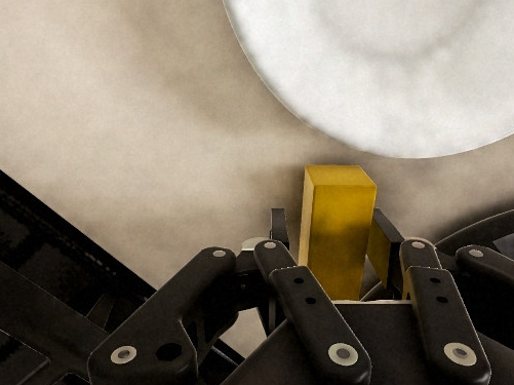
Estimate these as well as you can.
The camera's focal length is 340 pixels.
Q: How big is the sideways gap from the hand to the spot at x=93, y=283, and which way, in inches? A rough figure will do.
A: 5 in left
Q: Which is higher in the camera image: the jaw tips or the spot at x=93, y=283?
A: the jaw tips
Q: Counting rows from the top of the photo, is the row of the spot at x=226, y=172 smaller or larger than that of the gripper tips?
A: smaller
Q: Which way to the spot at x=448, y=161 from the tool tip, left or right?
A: right
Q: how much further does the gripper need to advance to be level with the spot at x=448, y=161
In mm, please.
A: approx. 8 mm
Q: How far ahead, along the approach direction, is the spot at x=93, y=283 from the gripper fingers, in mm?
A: approx. 9 mm
